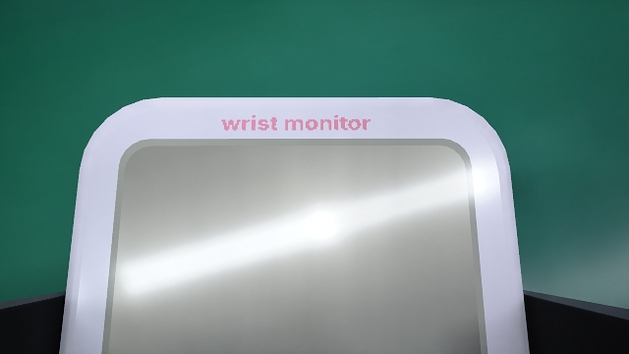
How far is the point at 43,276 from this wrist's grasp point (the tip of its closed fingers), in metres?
0.090

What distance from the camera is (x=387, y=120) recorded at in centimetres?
8.2

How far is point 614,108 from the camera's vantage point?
0.165 meters

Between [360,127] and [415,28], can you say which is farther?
[415,28]

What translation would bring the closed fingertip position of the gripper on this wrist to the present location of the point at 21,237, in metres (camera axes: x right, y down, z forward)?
(-0.083, -0.009, 0.056)

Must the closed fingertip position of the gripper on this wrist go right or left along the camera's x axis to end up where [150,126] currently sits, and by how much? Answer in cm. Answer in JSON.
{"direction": "left", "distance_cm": 2.3}

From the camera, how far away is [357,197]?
0.079 metres

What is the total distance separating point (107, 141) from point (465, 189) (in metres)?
0.057

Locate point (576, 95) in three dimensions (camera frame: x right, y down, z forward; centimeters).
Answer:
(8.6, -2.7, 16.7)

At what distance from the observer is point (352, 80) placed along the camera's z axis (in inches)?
6.65

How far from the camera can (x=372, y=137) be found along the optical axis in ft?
0.267

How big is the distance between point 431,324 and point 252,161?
37 mm

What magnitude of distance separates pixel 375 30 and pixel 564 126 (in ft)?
0.228

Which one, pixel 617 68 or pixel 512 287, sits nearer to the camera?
pixel 512 287

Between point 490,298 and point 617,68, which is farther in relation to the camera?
point 617,68

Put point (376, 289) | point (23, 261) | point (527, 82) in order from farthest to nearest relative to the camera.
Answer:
point (527, 82), point (23, 261), point (376, 289)

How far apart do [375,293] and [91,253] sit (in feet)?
0.141

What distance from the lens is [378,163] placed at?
0.080m

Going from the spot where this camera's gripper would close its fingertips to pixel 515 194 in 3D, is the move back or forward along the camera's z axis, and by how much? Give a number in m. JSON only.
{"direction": "forward", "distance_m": 0.062}

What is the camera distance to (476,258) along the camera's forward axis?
7.7cm

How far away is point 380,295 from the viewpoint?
2.96 inches

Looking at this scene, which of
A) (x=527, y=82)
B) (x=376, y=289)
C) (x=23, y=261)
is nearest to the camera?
(x=376, y=289)

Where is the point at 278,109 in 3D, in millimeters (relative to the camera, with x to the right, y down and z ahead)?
(-6, -11, 82)

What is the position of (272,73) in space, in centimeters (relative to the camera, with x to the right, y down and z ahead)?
(-1.4, -3.5, 17.0)

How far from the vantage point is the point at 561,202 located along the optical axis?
153 millimetres

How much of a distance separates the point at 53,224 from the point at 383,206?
11.3 centimetres
